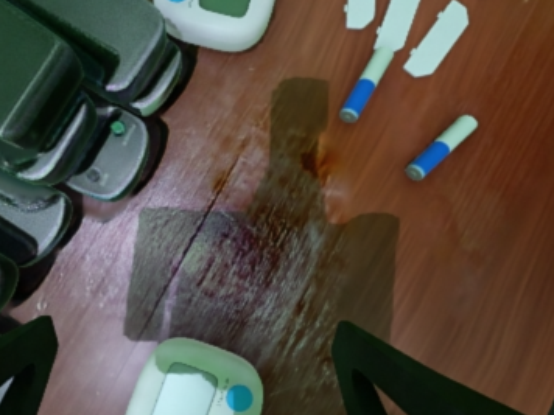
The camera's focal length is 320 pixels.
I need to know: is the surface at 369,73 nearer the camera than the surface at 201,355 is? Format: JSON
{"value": false}
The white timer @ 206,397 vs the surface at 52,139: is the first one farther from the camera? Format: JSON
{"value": true}
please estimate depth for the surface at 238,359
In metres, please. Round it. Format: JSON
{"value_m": 0.16}
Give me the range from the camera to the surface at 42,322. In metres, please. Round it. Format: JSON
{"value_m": 0.08}
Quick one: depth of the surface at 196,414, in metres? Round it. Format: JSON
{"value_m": 0.14}
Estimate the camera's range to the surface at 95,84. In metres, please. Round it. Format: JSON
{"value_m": 0.14}
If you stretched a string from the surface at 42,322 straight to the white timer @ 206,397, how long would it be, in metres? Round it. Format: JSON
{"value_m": 0.10}
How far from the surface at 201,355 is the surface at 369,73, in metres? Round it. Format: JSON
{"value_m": 0.18}
